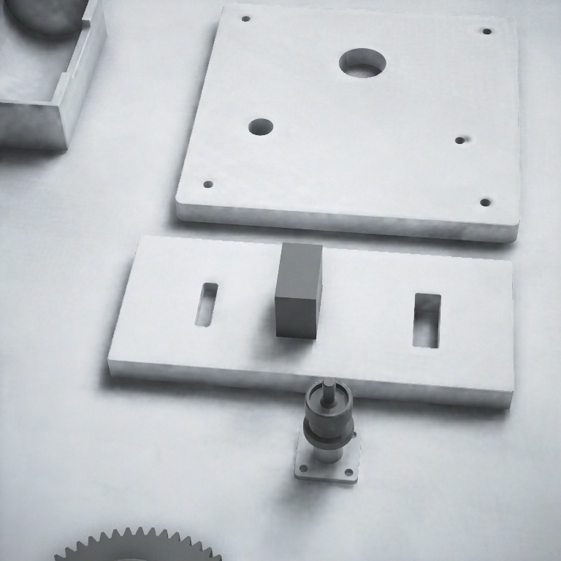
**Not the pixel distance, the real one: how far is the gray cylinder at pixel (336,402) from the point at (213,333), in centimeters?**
5.4 cm.

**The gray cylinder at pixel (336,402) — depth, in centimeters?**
31.7 cm.

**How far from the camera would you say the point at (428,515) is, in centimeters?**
32.3 cm.

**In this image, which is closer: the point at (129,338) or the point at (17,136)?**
The point at (129,338).

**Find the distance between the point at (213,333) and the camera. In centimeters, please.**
35.6 cm.

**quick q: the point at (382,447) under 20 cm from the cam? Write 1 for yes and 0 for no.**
0

